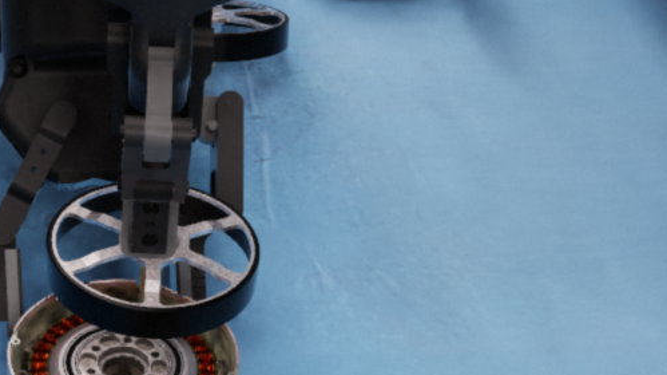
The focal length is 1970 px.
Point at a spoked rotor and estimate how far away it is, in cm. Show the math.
Position in the image: (210, 206)
Opposite edges: (45, 254), (257, 269)
Apparent size = √((257 − 45)² + (269 − 254)²) = 213 px
Actual size ≈ 8.5 cm
Distance = focal length × actual size / apparent size = 1970 × 8.5 / 213 = 78.6 cm
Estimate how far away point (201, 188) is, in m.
0.974
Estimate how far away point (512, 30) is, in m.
1.120
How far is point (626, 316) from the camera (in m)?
0.924
